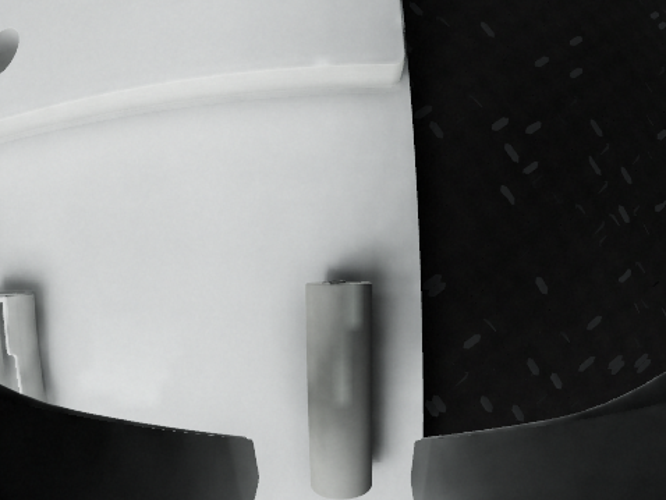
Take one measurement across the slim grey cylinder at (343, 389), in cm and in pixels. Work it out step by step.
Actual size ≈ 1.4 cm
Edges: (308, 389), (372, 389)
Apparent size = 372 - 308 = 64 px
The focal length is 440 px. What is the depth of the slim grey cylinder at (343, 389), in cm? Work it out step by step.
Distance from the camera = focal length * actual size / apparent size = 440 * 1.4 / 64 = 9.6 cm
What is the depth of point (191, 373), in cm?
10.7
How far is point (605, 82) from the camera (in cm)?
11.3
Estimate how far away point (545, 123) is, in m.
0.113
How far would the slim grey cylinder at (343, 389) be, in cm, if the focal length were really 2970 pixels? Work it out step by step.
Distance from the camera = focal length * actual size / apparent size = 2970 * 1.4 / 64 = 65.0 cm
